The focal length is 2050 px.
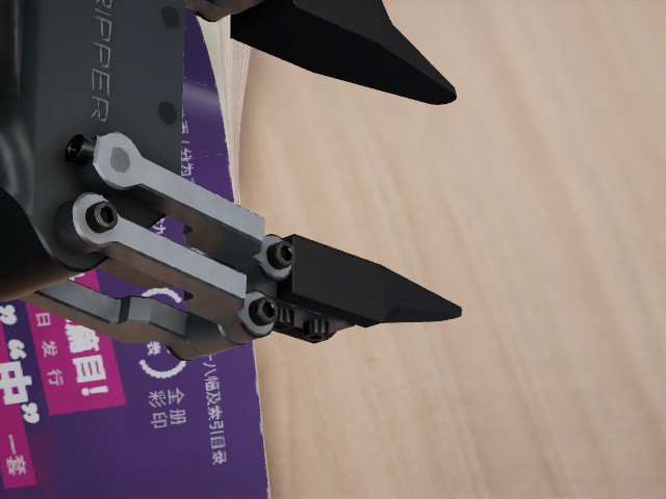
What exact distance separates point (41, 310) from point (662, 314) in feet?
0.630

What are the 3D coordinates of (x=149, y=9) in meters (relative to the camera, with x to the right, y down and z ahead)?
(-0.035, -0.046, 0.390)

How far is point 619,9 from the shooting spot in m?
0.667

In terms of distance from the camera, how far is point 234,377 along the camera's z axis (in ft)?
2.047

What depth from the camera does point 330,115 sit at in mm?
661

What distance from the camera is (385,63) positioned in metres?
0.449

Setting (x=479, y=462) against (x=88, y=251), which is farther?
(x=479, y=462)

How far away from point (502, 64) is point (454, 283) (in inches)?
3.00

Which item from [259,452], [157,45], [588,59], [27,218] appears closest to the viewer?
[27,218]

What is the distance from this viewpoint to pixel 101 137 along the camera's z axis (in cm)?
36.5

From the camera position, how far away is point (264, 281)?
1.307 feet

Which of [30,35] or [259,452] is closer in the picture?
[30,35]

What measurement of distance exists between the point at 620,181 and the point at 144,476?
176 mm

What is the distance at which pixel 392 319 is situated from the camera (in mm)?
441

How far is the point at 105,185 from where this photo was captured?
364 millimetres

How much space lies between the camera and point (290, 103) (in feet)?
2.177

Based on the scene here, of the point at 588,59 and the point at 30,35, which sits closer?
the point at 30,35

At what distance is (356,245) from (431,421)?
62mm

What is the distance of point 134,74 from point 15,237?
0.138 ft

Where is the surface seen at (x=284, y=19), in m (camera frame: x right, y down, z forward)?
(-0.010, -0.048, 0.428)

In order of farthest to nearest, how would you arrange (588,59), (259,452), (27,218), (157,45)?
(588,59)
(259,452)
(157,45)
(27,218)

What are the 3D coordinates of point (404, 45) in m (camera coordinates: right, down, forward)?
(0.016, -0.045, 0.449)

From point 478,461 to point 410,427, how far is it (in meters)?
0.023
